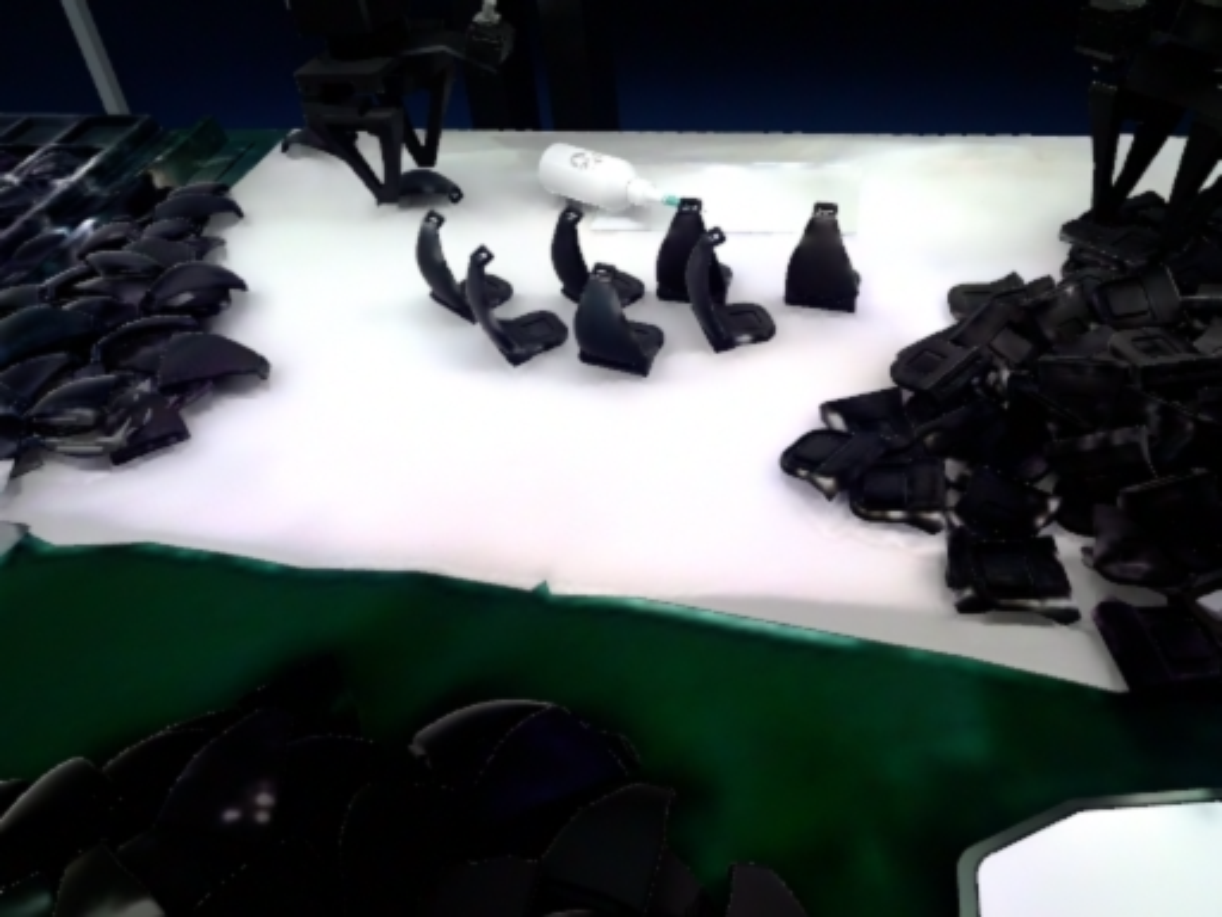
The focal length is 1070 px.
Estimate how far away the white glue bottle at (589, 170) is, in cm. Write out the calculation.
True size: about 3.4 cm
Opposite edges: (581, 200), (594, 152)
Apparent size = sqrt((594 - 581)^2 + (200 - 152)^2) = 50 px
Distance from the camera = focal length * true size / apparent size = 1070 * 3.4 / 50 = 72.8 cm
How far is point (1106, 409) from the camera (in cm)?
50.0
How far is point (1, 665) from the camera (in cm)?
48.4
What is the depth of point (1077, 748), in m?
0.406
